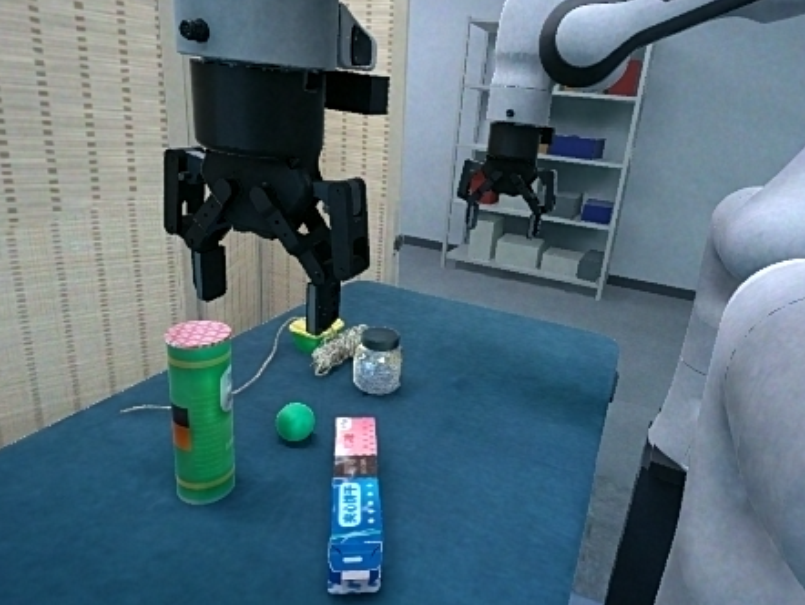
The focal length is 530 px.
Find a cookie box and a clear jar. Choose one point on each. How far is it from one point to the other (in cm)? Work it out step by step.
Cookie box: pixel (345, 565), depth ≈ 51.0 cm
Clear jar: pixel (376, 376), depth ≈ 85.4 cm
Difference in the image plane ≈ 12.5 cm
Depth difference = 85.4 - 51.0 = 34.4 cm
Straight-line distance = √(difference in the image plane² + depth difference²) = √(12.5² + 34.4²) = 36.6 cm
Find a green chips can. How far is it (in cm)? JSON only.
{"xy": [212, 370], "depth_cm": 57.1}
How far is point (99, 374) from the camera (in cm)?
106.9
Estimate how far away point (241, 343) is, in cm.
101.8
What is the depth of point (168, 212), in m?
0.36
